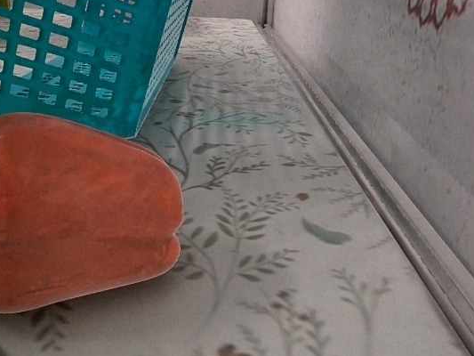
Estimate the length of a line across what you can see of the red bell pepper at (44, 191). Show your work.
Actual size ≈ 6.1 cm
Edges: (24, 112), (71, 298)
Size in pixels = √((71 - 24)² + (298 - 112)²) = 192 px
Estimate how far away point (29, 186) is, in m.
0.137
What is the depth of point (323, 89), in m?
0.576
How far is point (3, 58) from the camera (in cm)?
24.8
